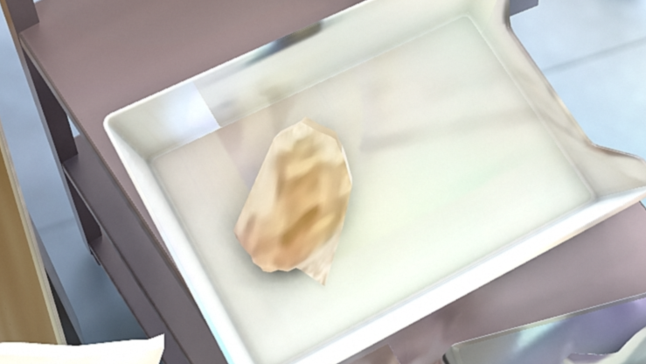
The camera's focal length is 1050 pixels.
Input: Distance between the white tray near [423, 82] and pixel [435, 3] please
(Unit: m) Round it. Format: JSON
Output: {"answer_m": 0.07}
Input: what depth is the white tray near [423, 82] at
(Unit: m) Round it. Format: JSON
Output: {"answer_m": 0.90}
Input: Estimate the distance between the camera and pixel [376, 174]. (Unit: m) Round it. Format: JSON
Output: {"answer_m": 0.86}
Input: In this picture, how far from the camera is pixel [361, 241] in m? Round it. Format: JSON
Output: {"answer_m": 0.84}
Input: closer one? pixel [435, 3] / pixel [513, 356]
Format: JSON
Output: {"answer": "pixel [513, 356]"}
Input: How much distance lies between pixel [376, 174] and pixel [361, 241], point to point in m? Round it. Format: JSON
Output: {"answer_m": 0.06}
Input: Estimate the camera's range to pixel [485, 134]. (Unit: m) Round it. Format: JSON
Output: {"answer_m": 0.88}
Input: How far does pixel [320, 220] lie from the point of view of this shot in m? Round it. Format: JSON
Output: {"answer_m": 0.82}
